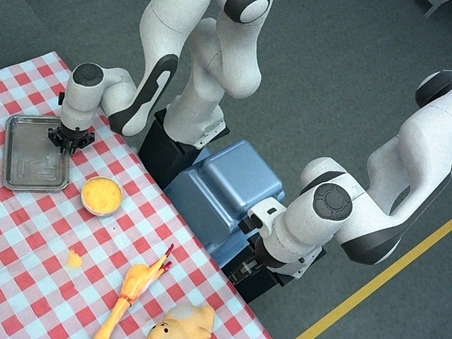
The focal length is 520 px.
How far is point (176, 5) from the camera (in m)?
1.068
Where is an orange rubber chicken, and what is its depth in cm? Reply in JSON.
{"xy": [133, 286], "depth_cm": 130.9}
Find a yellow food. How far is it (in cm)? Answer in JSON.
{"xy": [98, 200], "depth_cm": 141.9}
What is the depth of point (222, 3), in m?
1.089
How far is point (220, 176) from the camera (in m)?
1.613
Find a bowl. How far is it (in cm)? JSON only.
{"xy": [96, 212], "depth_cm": 139.2}
